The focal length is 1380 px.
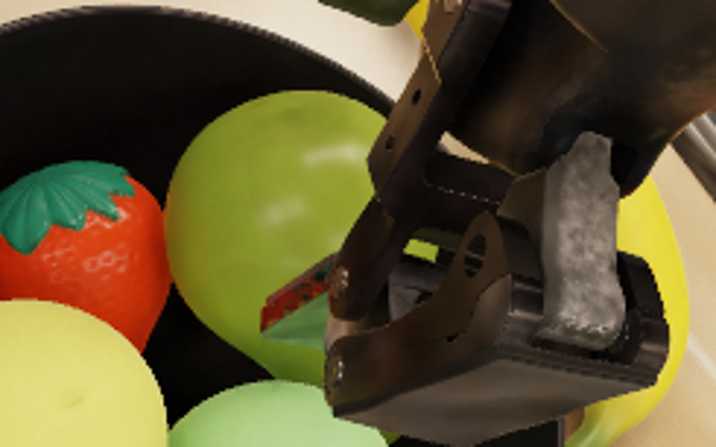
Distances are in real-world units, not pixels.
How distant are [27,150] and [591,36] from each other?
0.203 meters

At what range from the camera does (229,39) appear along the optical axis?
0.344m

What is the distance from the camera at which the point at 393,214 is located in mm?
222

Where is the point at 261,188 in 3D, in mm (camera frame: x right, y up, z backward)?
(-21, 8, -309)

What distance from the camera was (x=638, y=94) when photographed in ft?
0.596

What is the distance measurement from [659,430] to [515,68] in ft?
0.851

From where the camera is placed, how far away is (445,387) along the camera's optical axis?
0.196 m

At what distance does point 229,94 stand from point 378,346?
0.516 ft

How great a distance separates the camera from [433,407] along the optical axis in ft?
0.688

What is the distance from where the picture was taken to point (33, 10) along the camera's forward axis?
1.306 ft

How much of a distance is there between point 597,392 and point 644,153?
1.37 inches

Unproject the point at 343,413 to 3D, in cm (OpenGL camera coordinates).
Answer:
(-0.2, -3.0, -21.9)

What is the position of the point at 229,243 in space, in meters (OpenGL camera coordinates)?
(-0.028, -0.005, -0.310)

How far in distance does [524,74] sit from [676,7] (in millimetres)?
35

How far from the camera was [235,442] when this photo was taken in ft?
0.986

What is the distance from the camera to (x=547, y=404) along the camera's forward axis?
20.4cm

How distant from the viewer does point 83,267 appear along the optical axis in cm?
31.5
